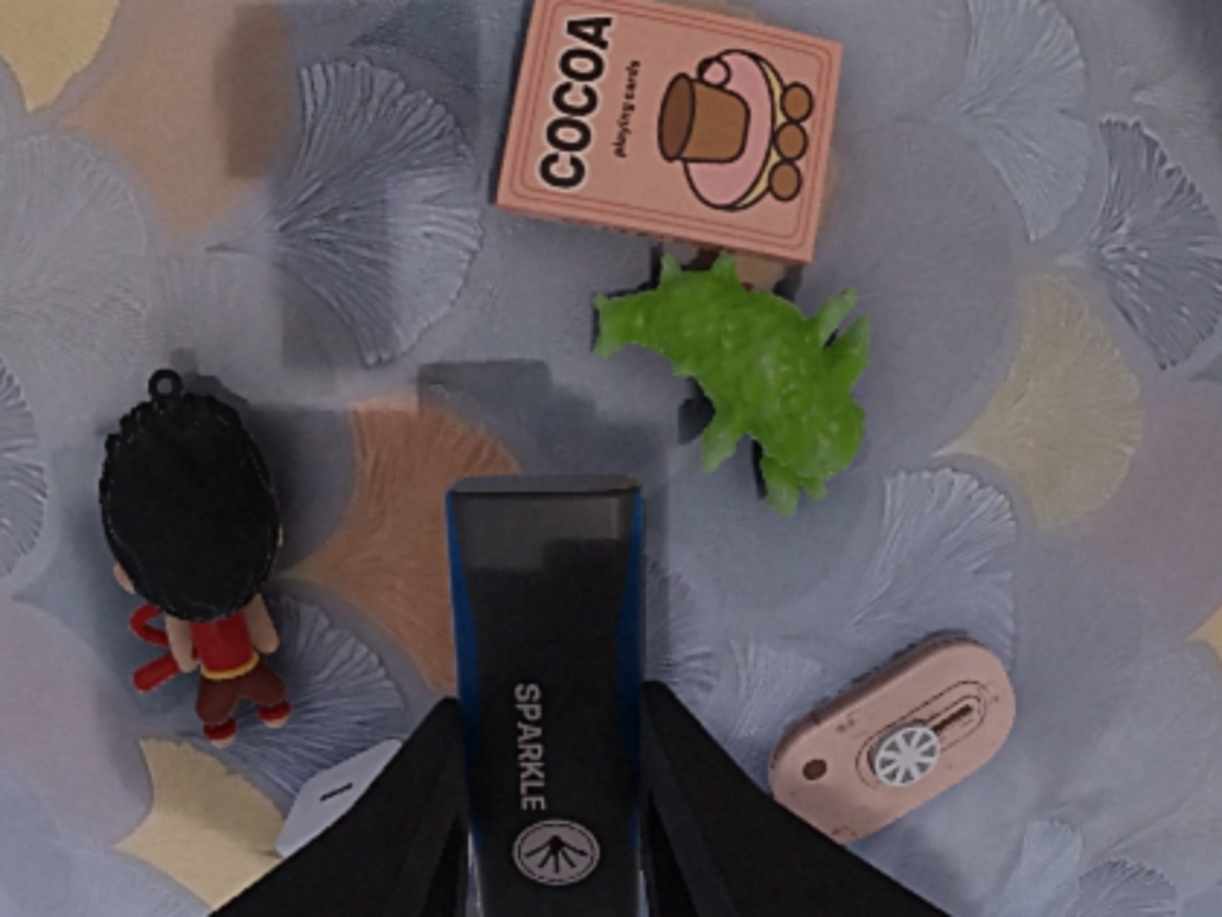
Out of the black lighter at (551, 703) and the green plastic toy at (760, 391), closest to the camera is the black lighter.
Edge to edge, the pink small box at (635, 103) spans 5.4 centimeters.
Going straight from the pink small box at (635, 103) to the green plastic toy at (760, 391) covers 5.2 centimeters.
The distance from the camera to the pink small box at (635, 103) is 13.7 centimeters.
